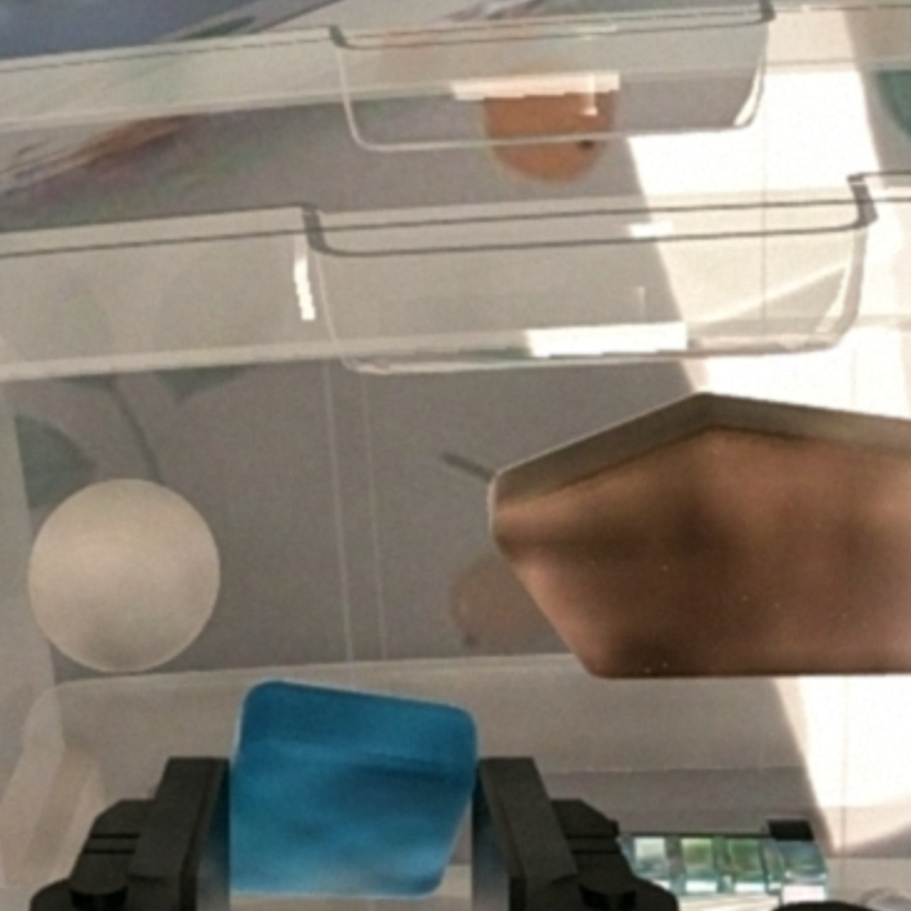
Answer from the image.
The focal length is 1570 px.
breadth of the white ball located at (x=118, y=582) ... 25 millimeters
nearest pick (the white ball located at (x=118, y=582), the blue eraser located at (x=380, y=762)) ... The blue eraser
